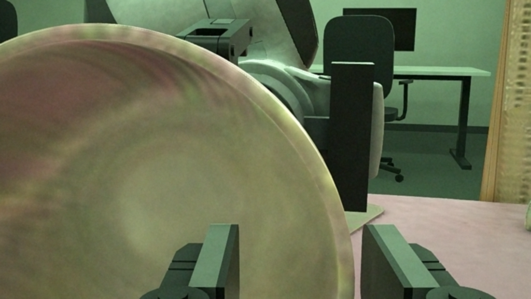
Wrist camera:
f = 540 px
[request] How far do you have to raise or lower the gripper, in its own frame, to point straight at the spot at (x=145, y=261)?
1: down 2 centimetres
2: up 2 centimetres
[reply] 1
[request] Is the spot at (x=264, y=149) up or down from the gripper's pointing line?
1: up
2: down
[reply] 1
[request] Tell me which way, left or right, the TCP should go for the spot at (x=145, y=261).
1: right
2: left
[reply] 2
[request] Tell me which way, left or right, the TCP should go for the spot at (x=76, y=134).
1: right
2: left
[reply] 2
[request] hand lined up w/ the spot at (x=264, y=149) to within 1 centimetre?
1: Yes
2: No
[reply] 2
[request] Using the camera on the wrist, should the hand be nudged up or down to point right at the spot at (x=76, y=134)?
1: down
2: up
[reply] 2
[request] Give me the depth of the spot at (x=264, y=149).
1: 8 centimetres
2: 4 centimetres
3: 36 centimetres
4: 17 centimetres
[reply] 4
